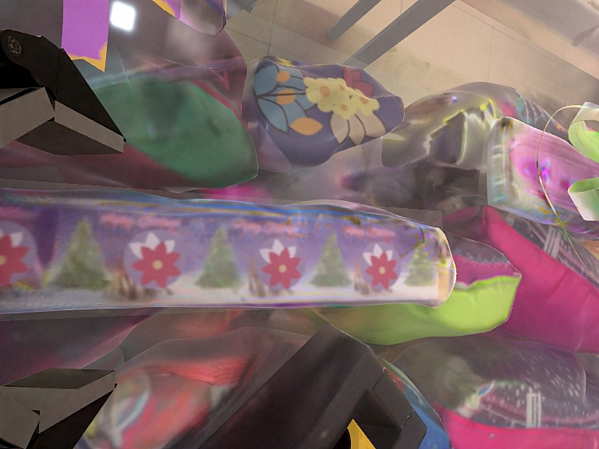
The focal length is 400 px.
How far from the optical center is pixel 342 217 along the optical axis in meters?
0.21

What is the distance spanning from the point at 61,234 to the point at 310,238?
0.11 metres

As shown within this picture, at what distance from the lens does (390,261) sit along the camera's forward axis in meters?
0.22

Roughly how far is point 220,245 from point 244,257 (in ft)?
0.04

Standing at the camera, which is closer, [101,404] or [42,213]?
[101,404]

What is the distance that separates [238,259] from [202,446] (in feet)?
0.28

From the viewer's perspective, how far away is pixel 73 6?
0.17 metres

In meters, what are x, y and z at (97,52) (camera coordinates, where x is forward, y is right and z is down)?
(0.176, -0.088, -0.075)

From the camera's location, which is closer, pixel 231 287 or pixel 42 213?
pixel 42 213

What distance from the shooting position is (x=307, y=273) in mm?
201

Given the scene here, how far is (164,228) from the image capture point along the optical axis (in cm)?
17.4

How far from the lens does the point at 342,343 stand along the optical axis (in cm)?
19.1

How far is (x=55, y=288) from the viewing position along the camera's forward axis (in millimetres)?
157

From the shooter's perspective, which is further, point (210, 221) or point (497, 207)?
point (497, 207)

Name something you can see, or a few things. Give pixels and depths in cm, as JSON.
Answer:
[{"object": "long wrapped gift", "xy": [350, 263], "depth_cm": 21.1}, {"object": "green ribbon bow", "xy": [580, 139], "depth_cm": 27.5}]

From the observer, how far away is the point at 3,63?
10.1 cm

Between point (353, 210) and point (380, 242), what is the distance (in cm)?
2.2

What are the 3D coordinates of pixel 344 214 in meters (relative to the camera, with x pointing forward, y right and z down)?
(0.210, 0.023, -0.005)
